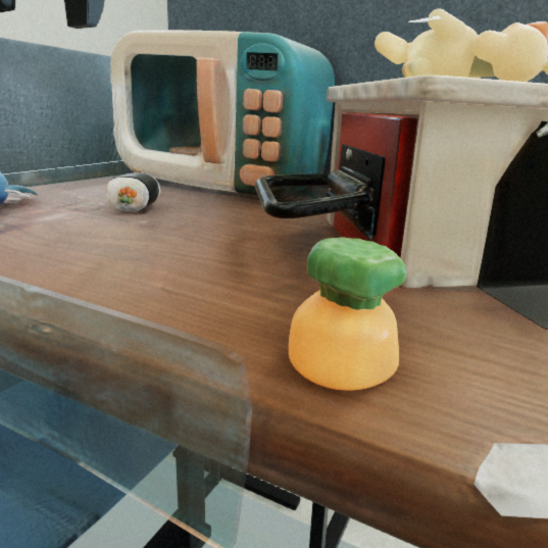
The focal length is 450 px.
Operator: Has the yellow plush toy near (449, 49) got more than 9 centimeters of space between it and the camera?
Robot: yep
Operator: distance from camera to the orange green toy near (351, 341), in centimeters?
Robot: 13.6 centimeters
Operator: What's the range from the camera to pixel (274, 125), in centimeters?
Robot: 39.9 centimeters
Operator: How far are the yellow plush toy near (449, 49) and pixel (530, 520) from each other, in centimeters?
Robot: 19.3 centimeters
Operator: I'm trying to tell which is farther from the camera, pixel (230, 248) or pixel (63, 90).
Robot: pixel (63, 90)
